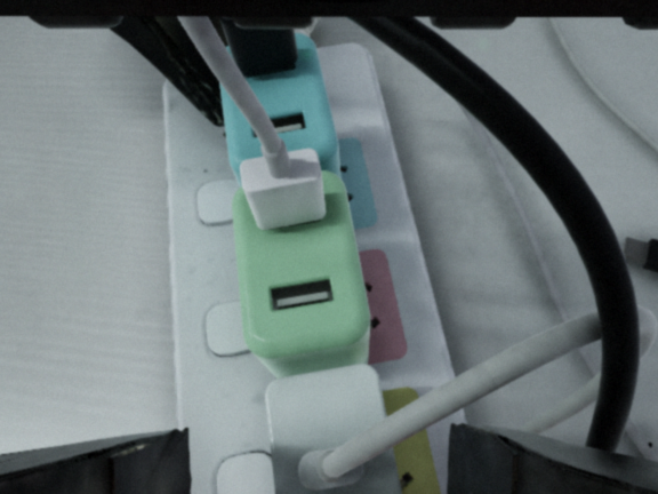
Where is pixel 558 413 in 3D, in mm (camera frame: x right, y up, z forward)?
(42, -31, 93)

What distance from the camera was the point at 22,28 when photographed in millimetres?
238

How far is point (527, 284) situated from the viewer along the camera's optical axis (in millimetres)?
179

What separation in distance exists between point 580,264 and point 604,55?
0.331 ft

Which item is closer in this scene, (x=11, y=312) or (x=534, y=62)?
(x=11, y=312)

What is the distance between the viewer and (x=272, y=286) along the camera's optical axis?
104mm

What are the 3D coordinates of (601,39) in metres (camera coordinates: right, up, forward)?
(0.120, 0.091, 0.222)

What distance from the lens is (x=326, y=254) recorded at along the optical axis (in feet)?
0.346

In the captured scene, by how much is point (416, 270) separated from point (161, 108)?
0.134 meters

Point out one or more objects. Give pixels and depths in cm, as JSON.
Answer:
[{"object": "black usb cable", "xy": [625, 336], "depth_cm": 5.0}, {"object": "white charging cable", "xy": [223, 65], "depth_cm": 6.4}, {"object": "white usb connector", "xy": [280, 201], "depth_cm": 9.7}]

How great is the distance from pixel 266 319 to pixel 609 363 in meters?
0.063

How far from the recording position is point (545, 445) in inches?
2.41

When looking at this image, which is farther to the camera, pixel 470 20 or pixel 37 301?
pixel 37 301

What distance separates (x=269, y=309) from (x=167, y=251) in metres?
0.101

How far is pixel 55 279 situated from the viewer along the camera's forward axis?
0.614 feet

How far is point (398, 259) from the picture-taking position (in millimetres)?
154

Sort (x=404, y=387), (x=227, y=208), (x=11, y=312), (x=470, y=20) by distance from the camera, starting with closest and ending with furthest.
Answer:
(x=470, y=20) → (x=404, y=387) → (x=227, y=208) → (x=11, y=312)

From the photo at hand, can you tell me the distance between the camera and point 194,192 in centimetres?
16.6
